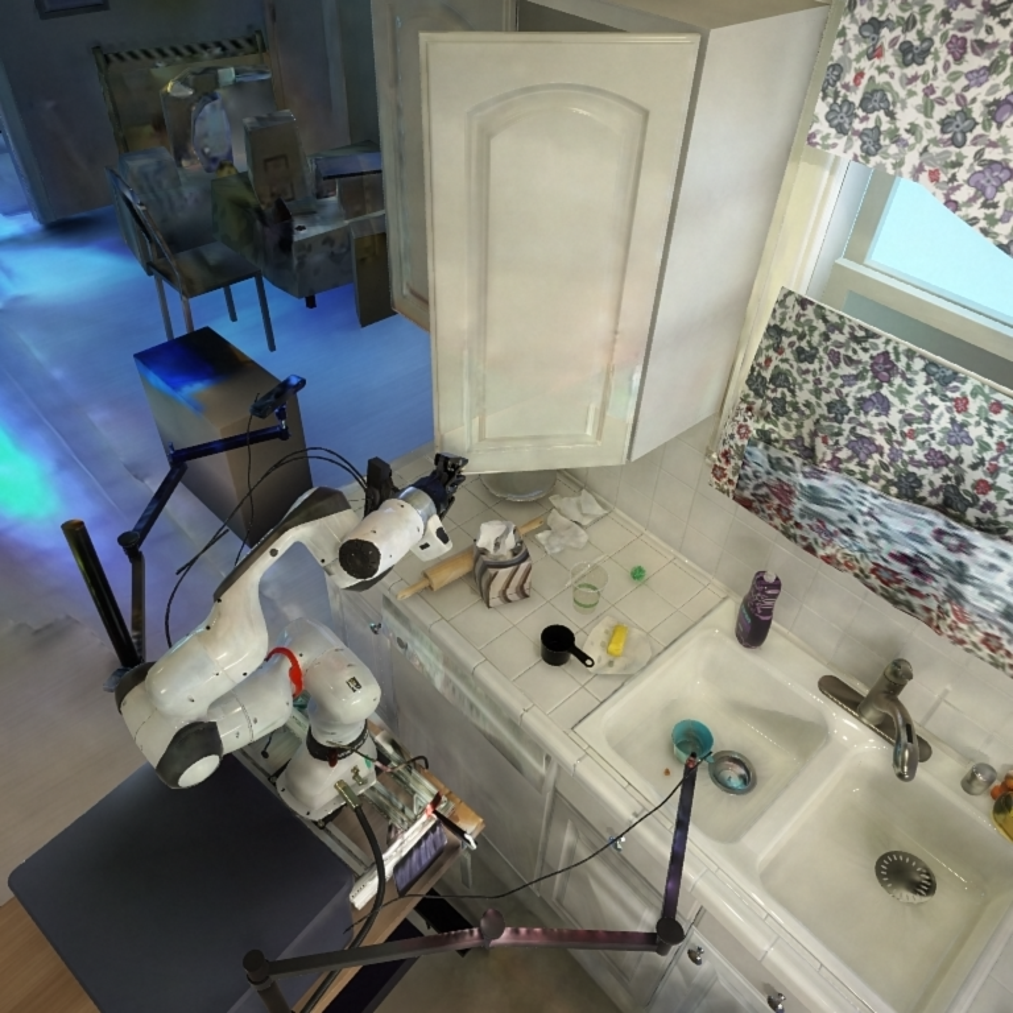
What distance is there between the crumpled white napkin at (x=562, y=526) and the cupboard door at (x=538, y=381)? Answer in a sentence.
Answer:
The direct distance between the crumpled white napkin at (x=562, y=526) and the cupboard door at (x=538, y=381) works out to 0.76 m.
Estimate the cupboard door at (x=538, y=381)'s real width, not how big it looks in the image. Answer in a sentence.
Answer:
The real width of the cupboard door at (x=538, y=381) is 0.37 m.
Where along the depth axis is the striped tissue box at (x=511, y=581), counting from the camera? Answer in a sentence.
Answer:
The photo places the striped tissue box at (x=511, y=581) at a depth of 1.90 m.
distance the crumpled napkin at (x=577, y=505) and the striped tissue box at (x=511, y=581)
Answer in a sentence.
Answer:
As the crow flies, the crumpled napkin at (x=577, y=505) to the striped tissue box at (x=511, y=581) is 0.37 m.
